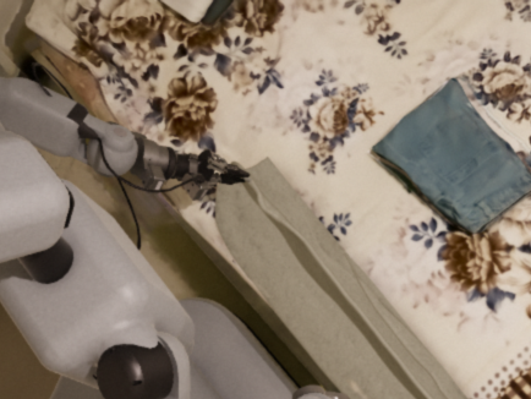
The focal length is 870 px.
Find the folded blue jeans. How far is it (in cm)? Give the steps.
Location: (428, 141)
Edges: (412, 111), (497, 216)
Size in pixels = √((497 − 412)² + (216 − 111)²) = 135 px
Real size ≈ 31.8 cm
Depth = focal length × real size ÷ size in pixels = 870 × 31.8 ÷ 135 = 204.9 cm
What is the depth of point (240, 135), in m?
2.117
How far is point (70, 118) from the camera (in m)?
1.632
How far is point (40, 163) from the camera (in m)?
1.149
